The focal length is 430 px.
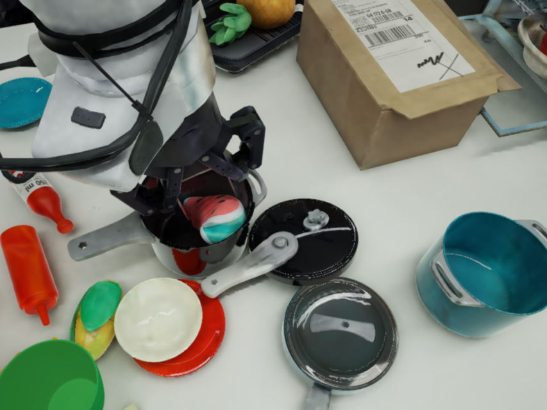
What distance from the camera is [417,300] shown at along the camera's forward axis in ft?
1.582

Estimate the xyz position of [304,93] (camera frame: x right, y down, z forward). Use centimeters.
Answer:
(4.7, -16.9, 65.2)

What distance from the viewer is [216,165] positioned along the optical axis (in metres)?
0.371

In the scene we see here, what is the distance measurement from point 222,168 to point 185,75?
0.450 feet

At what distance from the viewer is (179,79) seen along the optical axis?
24.6cm

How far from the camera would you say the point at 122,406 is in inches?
15.61

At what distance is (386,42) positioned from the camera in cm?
54.5

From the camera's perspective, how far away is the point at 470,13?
78.5cm

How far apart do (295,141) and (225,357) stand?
0.997 ft

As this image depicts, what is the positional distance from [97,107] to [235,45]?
49.9cm

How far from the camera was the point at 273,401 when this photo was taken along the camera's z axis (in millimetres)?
411

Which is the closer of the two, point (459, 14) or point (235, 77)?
point (235, 77)

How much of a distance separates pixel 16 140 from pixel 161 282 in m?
0.301

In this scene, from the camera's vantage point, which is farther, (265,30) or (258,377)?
(265,30)

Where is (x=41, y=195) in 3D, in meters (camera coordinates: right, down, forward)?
(-0.259, -0.011, 0.475)

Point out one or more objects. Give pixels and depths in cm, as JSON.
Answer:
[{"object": "brown cardboard box", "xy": [381, 110], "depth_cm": 48.6}, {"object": "red squeeze bottle", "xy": [36, 300], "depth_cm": 41.1}, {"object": "cream bowl", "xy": [173, 322], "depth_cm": 43.9}, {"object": "teal pot", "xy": [516, 276], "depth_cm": 47.9}, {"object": "watermelon slice toy", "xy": [206, 217], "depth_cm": 43.1}, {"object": "black pot lid", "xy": [308, 237], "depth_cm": 47.1}]

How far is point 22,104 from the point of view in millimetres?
582

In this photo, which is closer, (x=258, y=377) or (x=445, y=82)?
(x=258, y=377)
